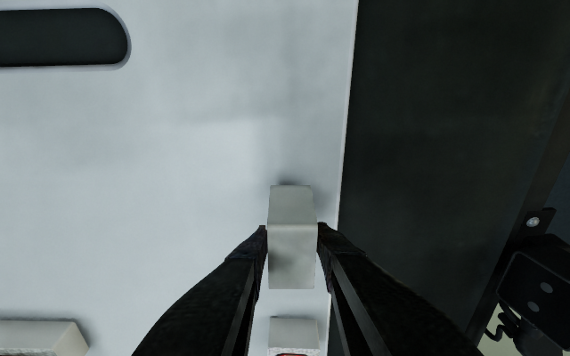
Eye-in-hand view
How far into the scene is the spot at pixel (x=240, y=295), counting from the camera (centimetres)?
Somewhere near 7.5 cm.

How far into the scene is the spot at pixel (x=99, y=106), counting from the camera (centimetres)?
Somewhere near 12.3 cm.

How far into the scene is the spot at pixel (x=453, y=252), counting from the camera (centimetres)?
Somewhere near 17.6 cm.

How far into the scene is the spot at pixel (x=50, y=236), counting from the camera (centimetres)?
Somewhere near 16.0 cm.

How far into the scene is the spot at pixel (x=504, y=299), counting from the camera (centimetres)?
Somewhere near 17.3 cm.

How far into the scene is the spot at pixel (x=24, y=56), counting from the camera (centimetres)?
Somewhere near 11.8 cm.

